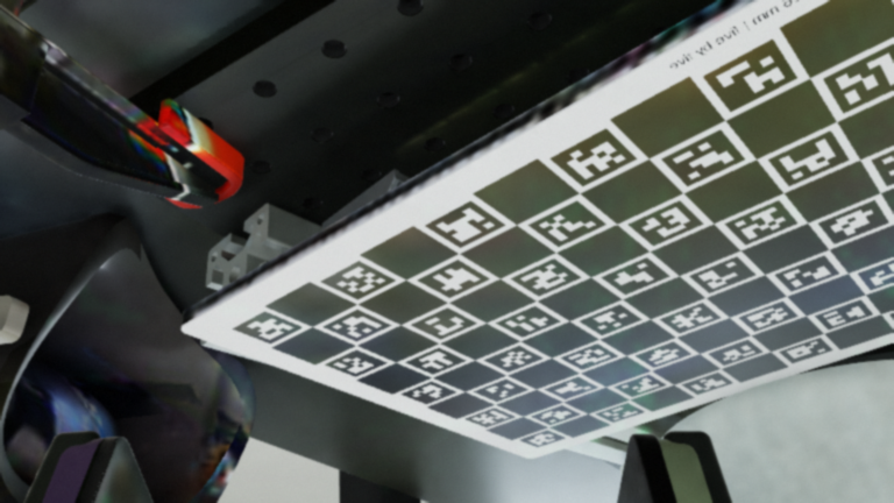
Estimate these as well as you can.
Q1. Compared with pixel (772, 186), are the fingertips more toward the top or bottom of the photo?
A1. bottom

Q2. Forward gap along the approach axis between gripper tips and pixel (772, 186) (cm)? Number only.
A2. 11.8

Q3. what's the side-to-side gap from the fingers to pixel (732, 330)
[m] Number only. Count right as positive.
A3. 0.107

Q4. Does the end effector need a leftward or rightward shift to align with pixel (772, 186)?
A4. right

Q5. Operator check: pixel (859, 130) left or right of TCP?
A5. right

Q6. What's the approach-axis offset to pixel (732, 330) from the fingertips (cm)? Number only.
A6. 14.8

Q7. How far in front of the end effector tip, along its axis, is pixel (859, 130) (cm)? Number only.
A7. 11.2

